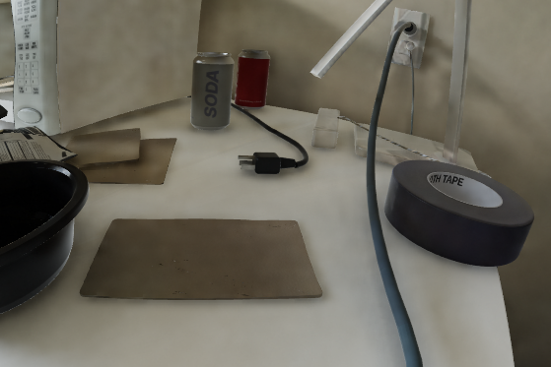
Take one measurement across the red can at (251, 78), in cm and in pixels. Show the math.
Physical size ≈ 6.4 cm
Edges: (236, 78), (268, 80)
Apparent size = √((268 − 236)² + (80 − 78)²) = 32 px
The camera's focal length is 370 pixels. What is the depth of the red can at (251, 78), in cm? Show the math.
Distance from the camera = focal length × physical size / apparent size = 370 × 6.4 / 32 = 74.0 cm
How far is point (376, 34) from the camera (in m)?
0.66
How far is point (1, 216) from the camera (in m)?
0.26
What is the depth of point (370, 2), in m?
0.63
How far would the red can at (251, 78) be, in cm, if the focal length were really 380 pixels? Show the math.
Distance from the camera = focal length × physical size / apparent size = 380 × 6.4 / 32 = 76.0 cm
